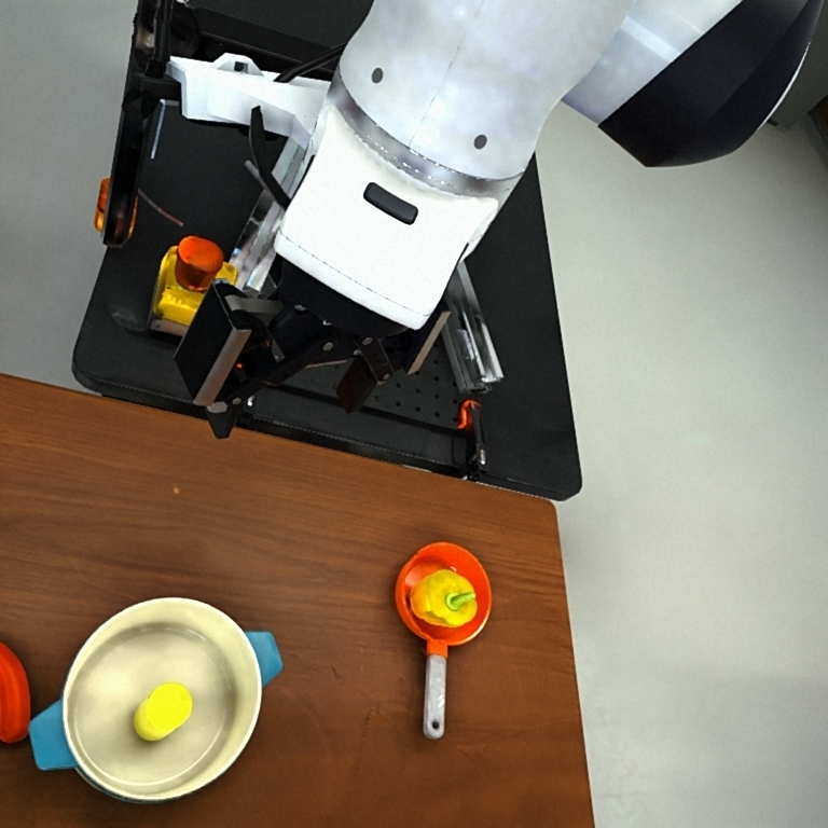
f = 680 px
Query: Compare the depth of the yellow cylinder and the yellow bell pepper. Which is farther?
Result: The yellow bell pepper sits farther back.
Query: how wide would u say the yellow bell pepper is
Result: Best guess: 2.1 in.
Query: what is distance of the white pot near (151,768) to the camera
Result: I'd say 18.1 in.
